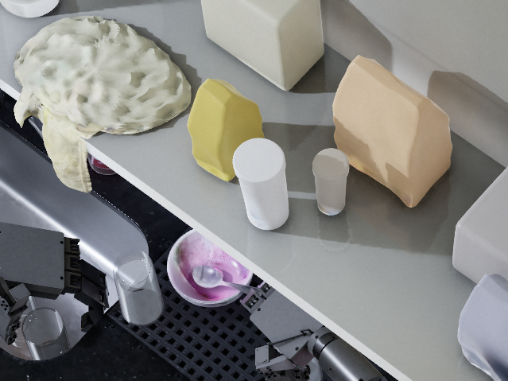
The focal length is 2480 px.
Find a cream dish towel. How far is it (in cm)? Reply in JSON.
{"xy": [63, 64], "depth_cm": 316.0}
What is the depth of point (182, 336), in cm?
358.6
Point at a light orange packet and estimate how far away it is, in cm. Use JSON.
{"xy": [378, 116], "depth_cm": 296.3}
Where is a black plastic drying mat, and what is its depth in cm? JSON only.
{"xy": [241, 343], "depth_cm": 357.7}
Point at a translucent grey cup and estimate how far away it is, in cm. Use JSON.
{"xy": [332, 182], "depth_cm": 298.5}
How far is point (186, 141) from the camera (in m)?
3.129
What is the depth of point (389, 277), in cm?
302.6
